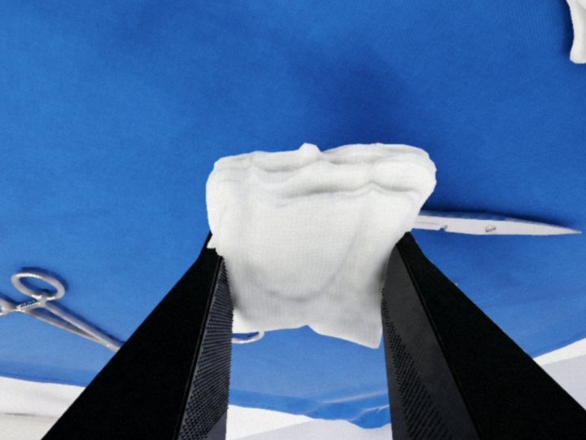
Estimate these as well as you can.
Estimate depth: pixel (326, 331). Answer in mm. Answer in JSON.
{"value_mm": 128}
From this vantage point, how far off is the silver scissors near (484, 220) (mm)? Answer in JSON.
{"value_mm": 202}
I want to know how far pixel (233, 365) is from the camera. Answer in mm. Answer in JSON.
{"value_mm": 365}
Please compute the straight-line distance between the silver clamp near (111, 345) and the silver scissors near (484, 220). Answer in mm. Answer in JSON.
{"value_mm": 262}
